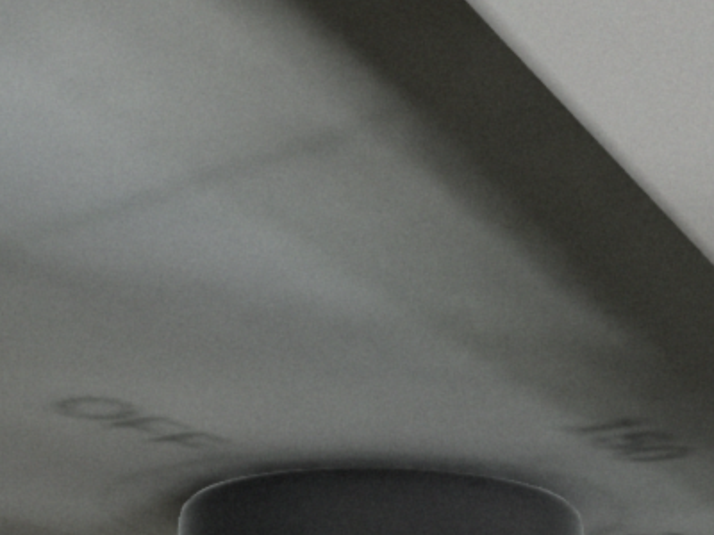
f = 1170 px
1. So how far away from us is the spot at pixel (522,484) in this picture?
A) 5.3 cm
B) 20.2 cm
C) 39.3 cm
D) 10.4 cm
D) 10.4 cm
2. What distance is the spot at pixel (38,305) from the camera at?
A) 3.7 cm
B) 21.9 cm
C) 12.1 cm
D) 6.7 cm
D) 6.7 cm
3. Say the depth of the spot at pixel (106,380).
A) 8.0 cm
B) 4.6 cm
A) 8.0 cm
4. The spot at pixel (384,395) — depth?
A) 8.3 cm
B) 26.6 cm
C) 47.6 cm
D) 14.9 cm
A) 8.3 cm
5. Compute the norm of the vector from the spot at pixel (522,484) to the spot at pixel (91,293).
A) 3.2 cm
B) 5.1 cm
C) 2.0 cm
B) 5.1 cm
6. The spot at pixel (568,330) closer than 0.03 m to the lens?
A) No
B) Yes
A) No
